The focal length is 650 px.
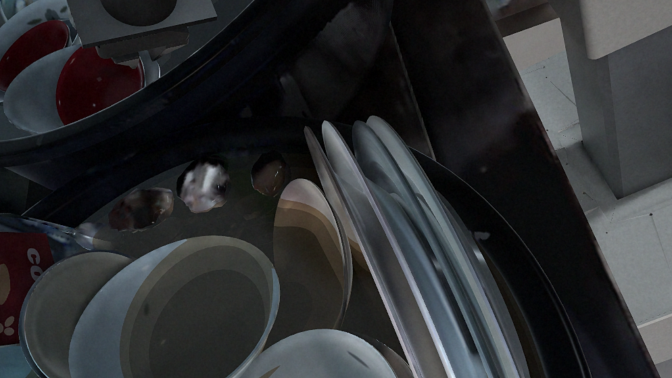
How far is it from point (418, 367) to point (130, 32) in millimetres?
347

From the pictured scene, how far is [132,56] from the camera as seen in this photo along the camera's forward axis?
0.508m

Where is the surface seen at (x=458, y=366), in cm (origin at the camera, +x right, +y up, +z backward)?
(5.2, -7.6, -28.1)

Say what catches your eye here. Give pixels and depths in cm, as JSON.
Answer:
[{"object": "white bowl", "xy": [93, 351], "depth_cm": 45.6}, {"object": "shallow dish", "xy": [314, 193], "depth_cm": 44.7}]

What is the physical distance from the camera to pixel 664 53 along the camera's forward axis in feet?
2.454

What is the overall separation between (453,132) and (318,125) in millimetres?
169

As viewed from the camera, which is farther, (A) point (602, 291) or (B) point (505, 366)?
(A) point (602, 291)

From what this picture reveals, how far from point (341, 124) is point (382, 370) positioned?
19.6cm

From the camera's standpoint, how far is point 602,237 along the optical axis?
95.6 cm

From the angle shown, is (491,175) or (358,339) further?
(491,175)

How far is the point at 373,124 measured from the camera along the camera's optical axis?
37.3 centimetres

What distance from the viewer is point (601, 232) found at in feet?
3.155

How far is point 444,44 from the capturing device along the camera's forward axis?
672 mm

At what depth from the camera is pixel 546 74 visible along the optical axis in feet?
3.751

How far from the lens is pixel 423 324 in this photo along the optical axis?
11.31 inches

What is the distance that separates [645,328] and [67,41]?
0.803 m

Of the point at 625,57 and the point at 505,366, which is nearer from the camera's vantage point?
the point at 505,366

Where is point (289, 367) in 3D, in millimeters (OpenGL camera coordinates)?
(-29, -113, -416)
